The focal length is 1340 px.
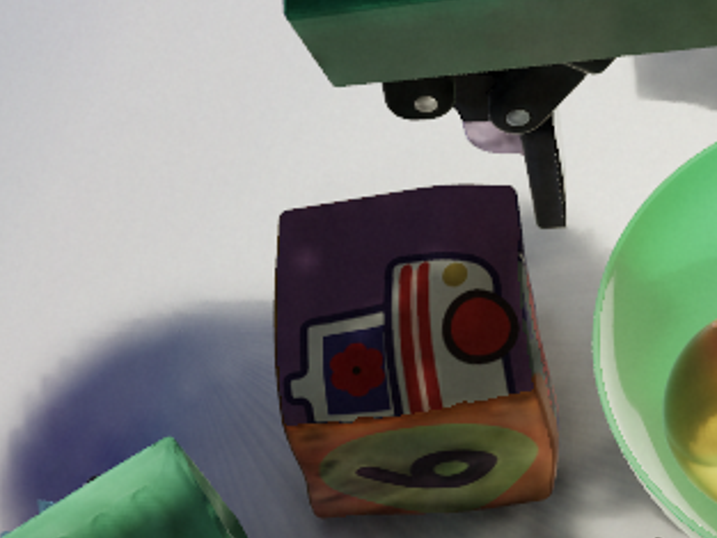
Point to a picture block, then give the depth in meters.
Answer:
[376,287], 0.395 meters

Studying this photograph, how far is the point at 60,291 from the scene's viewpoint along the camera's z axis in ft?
1.729

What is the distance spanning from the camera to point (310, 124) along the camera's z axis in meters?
0.546

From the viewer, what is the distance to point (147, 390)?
0.494 metres

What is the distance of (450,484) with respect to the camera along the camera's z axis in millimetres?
425

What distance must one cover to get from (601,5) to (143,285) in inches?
16.03

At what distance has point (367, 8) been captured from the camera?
5.01 inches

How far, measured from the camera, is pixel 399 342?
15.07 inches

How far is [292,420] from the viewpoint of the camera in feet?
1.260

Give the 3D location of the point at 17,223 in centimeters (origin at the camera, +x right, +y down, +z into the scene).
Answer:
(-13.4, -1.7, 55.0)

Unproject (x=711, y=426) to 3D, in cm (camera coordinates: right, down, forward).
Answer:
(10.2, 4.6, 38.0)

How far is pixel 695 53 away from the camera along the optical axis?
0.524 metres
